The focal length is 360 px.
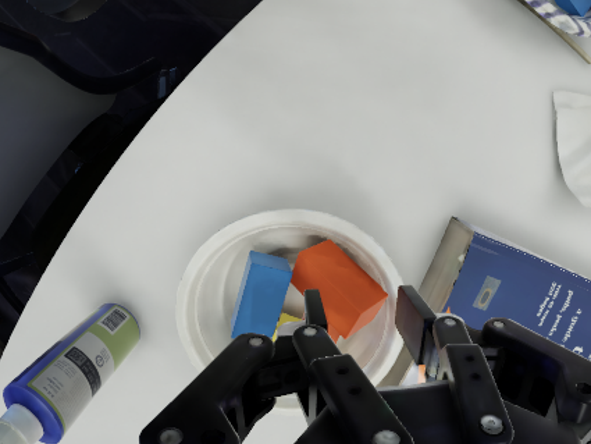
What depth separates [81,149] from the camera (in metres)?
0.527

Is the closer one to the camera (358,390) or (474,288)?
(358,390)

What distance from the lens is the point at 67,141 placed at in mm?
450

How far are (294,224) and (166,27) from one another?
992 millimetres

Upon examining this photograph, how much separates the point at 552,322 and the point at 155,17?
45.78 inches

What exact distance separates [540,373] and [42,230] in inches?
28.97

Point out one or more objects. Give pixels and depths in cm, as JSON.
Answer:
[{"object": "spray bottle", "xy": [66, 397], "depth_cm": 18.0}, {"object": "red block", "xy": [333, 274], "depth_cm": 23.0}]

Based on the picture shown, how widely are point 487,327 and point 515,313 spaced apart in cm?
16.2

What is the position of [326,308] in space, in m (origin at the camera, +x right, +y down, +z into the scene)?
(0.020, 0.057, 0.234)

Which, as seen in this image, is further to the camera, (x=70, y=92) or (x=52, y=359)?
(x=70, y=92)

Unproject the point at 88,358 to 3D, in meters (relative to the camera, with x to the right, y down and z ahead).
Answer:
(-0.148, 0.097, 0.218)

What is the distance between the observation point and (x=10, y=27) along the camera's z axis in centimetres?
17.1

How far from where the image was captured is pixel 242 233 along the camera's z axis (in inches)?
8.50

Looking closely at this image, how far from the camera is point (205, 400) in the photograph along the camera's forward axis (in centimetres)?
8.3

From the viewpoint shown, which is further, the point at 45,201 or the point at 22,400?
the point at 45,201

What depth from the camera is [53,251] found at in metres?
0.574

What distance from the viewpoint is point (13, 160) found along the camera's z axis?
1.283 feet

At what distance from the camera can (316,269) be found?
0.758ft
